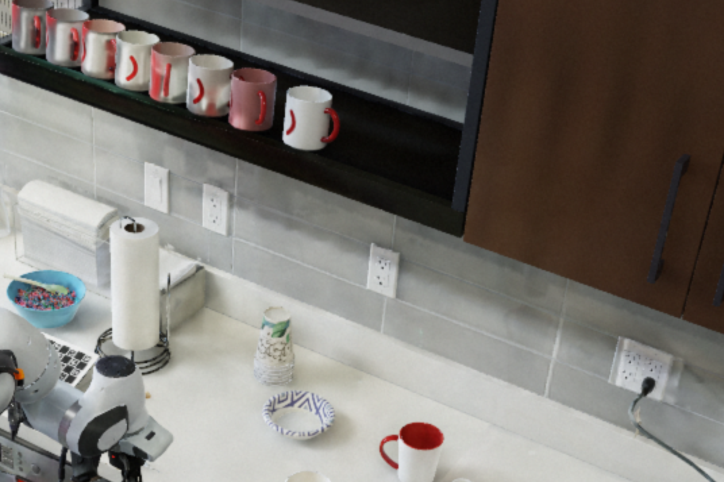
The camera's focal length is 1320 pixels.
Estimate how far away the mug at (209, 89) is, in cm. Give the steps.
Physical size ~ 12.4 cm
Edge pixels: (207, 117), (212, 55)
Size in the image = sqrt((212 - 207)**2 + (117 - 55)**2) = 62 px
Distance = focal length * physical size / size in the image = 1320 * 12.4 / 62 = 264.0 cm
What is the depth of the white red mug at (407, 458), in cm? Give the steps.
Physical size ~ 12.4 cm
Edge pixels: (401, 481), (417, 422)
Size in the image = sqrt((417 - 401)**2 + (481 - 422)**2) = 61 px
Distance = focal length * physical size / size in the image = 1320 * 12.4 / 61 = 268.3 cm
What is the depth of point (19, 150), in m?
3.23
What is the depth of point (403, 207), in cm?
232.6
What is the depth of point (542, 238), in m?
2.22
